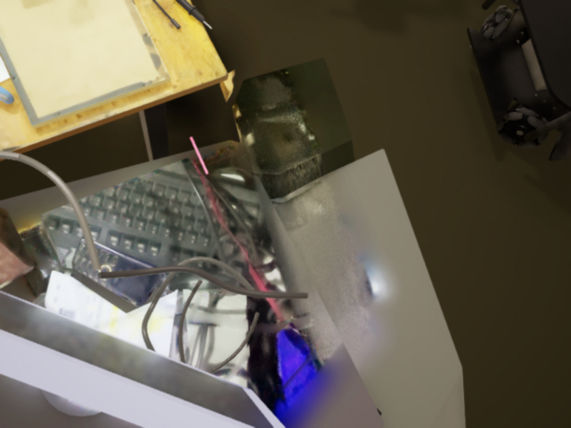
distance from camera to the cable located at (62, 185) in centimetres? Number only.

59.9

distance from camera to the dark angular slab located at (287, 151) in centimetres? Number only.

77.9

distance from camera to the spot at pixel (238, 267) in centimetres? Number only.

71.8

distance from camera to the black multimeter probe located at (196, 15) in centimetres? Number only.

66.7

